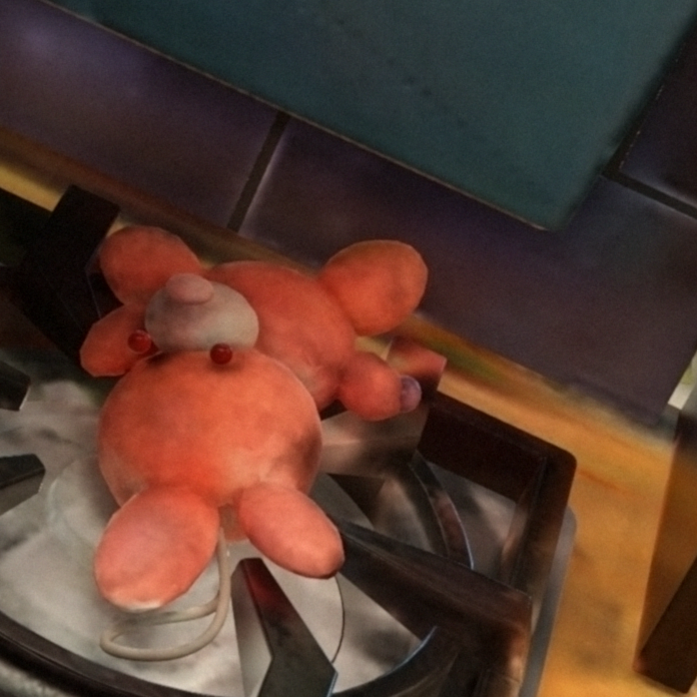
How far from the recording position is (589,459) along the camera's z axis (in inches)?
24.48

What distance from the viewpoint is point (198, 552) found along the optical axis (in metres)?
0.48

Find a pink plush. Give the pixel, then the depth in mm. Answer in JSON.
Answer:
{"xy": [186, 390], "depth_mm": 494}

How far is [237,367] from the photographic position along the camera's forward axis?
19.64 inches

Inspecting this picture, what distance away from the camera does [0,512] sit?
1.590 feet

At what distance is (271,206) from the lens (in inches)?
24.86

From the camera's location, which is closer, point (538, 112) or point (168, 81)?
point (538, 112)

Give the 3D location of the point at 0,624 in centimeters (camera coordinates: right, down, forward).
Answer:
(-5.2, 4.2, 46.3)

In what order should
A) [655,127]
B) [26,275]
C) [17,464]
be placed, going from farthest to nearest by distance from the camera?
[655,127]
[26,275]
[17,464]

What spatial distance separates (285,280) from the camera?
20.79 inches

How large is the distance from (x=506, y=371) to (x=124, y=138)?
0.09 m

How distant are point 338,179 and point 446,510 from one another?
113 millimetres

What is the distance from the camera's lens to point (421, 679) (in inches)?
19.40

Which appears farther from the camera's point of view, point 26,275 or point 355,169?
point 355,169

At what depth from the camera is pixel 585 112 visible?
566 mm

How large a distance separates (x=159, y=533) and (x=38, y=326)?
6.7cm

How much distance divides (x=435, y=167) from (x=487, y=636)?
111mm

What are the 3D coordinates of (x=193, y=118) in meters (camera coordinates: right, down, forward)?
(-0.031, -0.047, 0.625)
